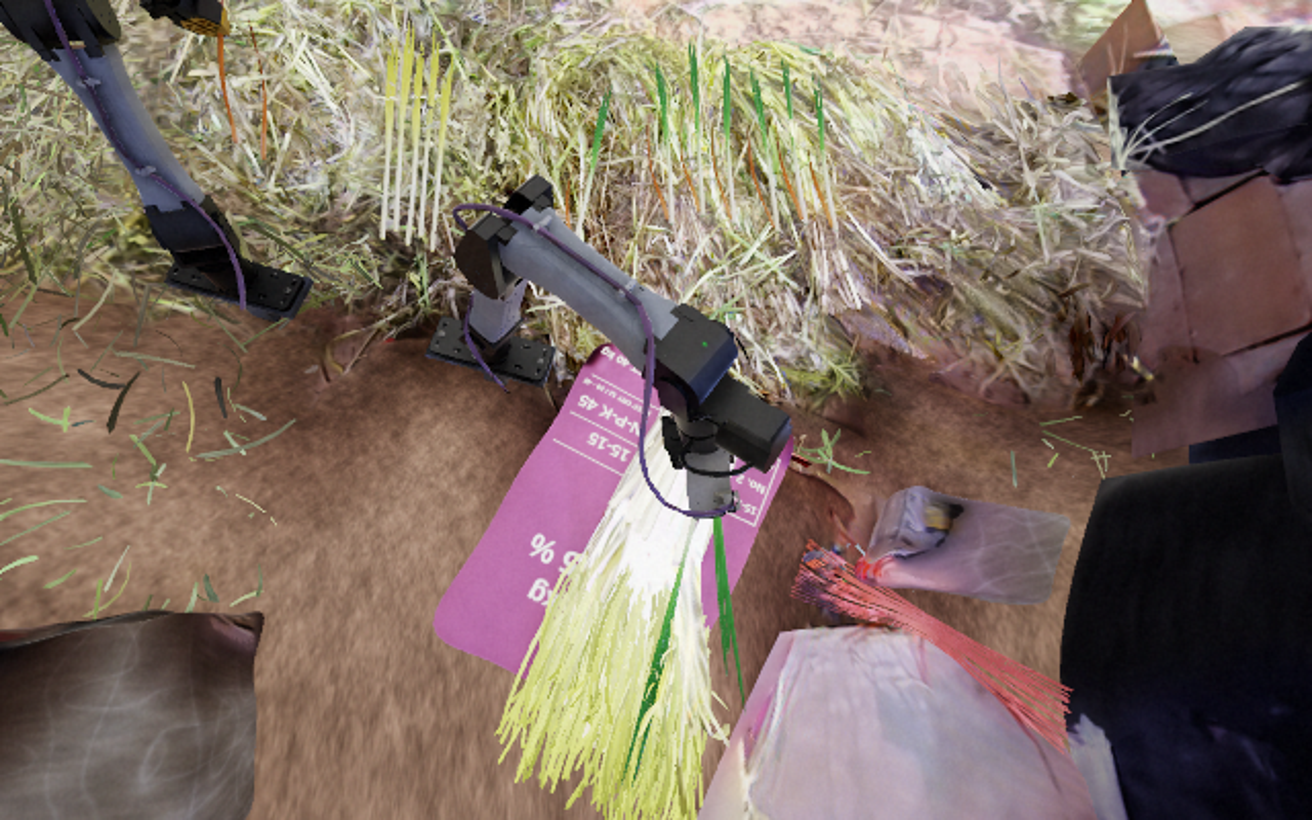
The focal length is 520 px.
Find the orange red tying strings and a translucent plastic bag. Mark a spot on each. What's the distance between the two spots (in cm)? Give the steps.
Orange red tying strings: at (827, 564), depth ≈ 99.0 cm
Translucent plastic bag: at (929, 558), depth ≈ 92.8 cm
Gap across the image ≈ 16.4 cm
Depth gap = 99.0 − 92.8 = 6.2 cm
Distance = √(gap across the image² + depth gap²) = √(16.4² + 6.2²) = 17.5 cm
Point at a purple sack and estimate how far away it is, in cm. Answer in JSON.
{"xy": [497, 620], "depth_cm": 73.6}
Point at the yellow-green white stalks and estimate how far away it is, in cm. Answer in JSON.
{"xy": [613, 642], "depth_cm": 68.2}
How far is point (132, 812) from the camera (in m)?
0.617
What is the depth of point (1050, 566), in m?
0.960
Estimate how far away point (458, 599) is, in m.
0.738
